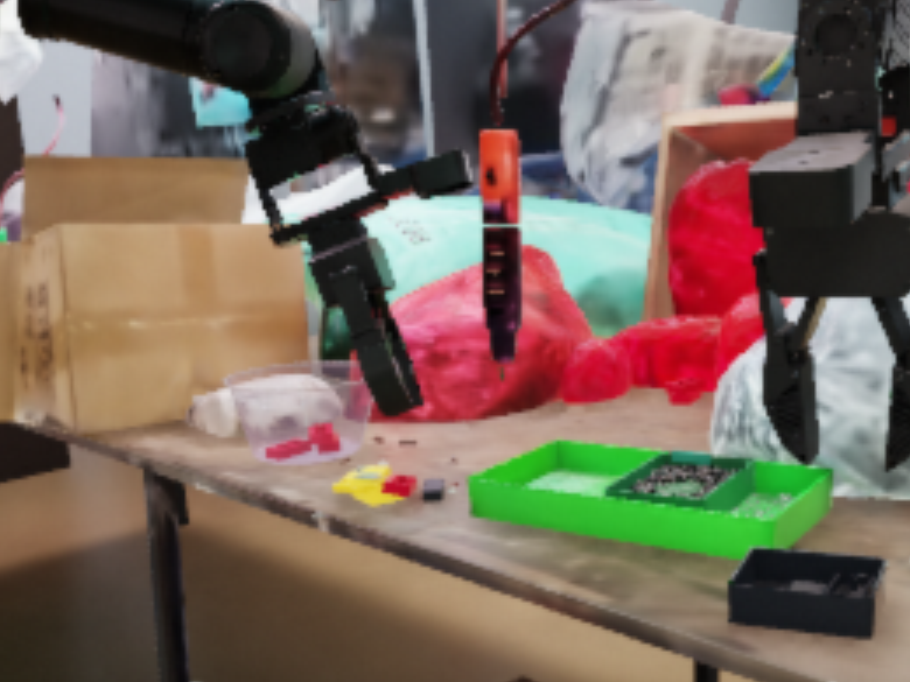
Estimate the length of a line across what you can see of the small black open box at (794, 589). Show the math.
Real size ≈ 8.9 cm
Endpoints: (728, 582), (885, 599)
Size in the image = √((885 - 728)² + (599 - 582)²) = 158 px
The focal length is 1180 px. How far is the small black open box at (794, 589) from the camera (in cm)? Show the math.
Depth = focal length × real size / size in the image = 1180 × 8.9 / 158 = 66.5 cm
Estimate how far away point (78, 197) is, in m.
1.467
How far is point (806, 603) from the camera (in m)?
0.689
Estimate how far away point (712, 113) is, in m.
1.476
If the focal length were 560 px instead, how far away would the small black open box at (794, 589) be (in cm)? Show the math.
Depth = focal length × real size / size in the image = 560 × 8.9 / 158 = 31.5 cm
